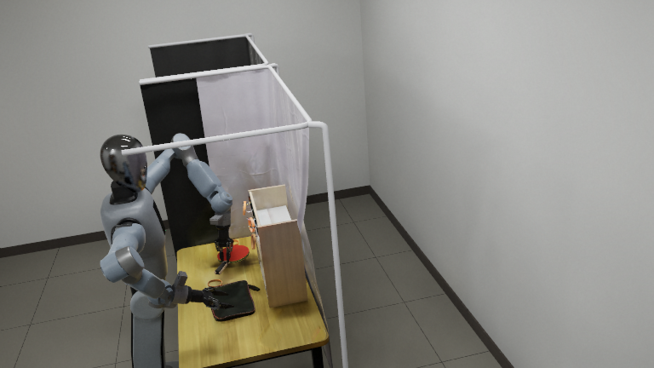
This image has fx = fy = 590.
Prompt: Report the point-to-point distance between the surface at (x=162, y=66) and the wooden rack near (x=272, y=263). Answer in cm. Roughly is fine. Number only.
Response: 190

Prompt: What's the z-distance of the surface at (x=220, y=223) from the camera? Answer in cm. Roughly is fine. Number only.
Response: 277

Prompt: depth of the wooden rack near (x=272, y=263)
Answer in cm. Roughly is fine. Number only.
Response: 252

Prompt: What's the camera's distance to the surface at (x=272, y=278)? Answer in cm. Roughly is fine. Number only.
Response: 255

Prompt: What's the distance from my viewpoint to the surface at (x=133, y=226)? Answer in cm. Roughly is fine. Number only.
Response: 225

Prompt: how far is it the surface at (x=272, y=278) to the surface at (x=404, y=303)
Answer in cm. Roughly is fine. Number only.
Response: 150

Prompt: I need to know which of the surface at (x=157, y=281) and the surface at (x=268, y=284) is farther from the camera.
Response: surface at (x=268, y=284)

